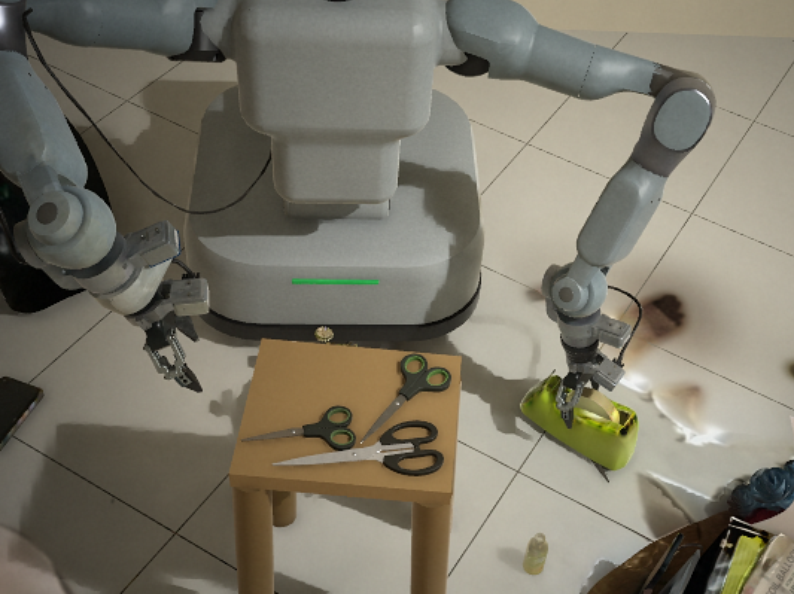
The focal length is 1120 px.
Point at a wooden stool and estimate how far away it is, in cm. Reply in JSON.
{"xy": [285, 396], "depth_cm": 157.1}
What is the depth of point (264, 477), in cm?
147.6
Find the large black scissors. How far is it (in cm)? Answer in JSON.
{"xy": [389, 442], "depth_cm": 152.3}
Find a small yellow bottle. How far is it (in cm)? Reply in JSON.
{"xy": [535, 563], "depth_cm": 189.0}
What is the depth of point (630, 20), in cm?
310.4
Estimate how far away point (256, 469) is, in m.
1.483
